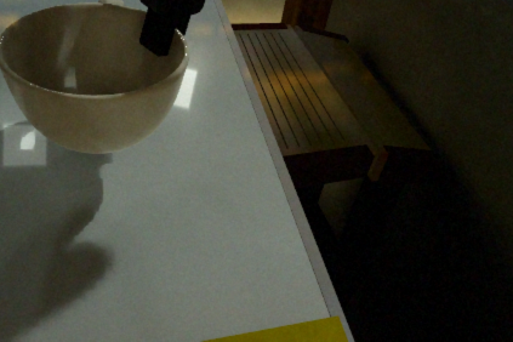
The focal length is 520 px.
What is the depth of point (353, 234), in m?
0.665
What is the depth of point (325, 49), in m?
0.718
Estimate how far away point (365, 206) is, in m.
0.633
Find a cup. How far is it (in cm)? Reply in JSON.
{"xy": [95, 49], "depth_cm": 35.3}
